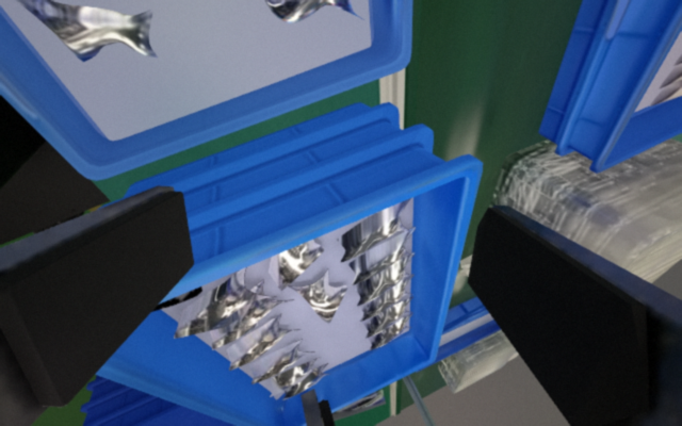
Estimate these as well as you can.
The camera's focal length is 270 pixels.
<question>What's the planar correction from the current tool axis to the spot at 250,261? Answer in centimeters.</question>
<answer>The in-plane displacement from the gripper axis to the spot at 250,261 amounts to 6.7 cm to the left and 7.9 cm down.</answer>
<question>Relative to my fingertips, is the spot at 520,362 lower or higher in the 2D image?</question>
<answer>The spot at 520,362 is lower in the 2D image.</answer>
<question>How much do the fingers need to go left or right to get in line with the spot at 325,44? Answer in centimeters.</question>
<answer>Best guess: 1.5 cm to the left.</answer>
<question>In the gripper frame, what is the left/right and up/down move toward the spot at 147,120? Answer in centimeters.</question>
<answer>Shift 21.6 cm to the left and 1.8 cm up.</answer>
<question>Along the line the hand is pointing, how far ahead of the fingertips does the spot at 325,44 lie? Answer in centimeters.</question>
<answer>It's 31.1 cm.</answer>
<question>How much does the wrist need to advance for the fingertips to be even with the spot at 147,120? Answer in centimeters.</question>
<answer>About 25.8 cm along the axis.</answer>
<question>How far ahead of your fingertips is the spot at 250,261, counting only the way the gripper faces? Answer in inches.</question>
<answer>About 4.5 in, forward only.</answer>
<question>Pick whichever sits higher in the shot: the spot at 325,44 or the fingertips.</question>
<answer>In the shot, the spot at 325,44 appears higher than the fingertips.</answer>
